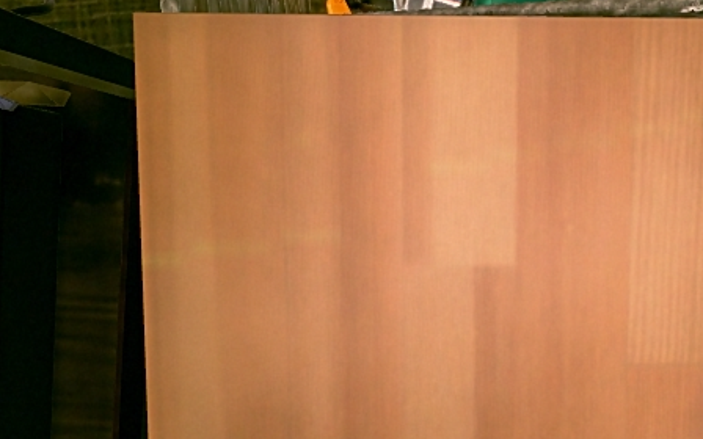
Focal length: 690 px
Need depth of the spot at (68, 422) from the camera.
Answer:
64.4 cm.
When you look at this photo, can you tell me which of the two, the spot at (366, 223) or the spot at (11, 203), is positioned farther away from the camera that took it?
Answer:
The spot at (11, 203).
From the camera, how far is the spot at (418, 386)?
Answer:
27.1 cm.
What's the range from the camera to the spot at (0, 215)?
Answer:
54.6 cm.
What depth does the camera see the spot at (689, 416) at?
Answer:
26.0 cm.
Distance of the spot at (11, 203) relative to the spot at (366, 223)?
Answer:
38.7 cm.
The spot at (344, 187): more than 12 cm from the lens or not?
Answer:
Yes.
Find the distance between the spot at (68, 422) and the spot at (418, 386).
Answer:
47.6 cm.
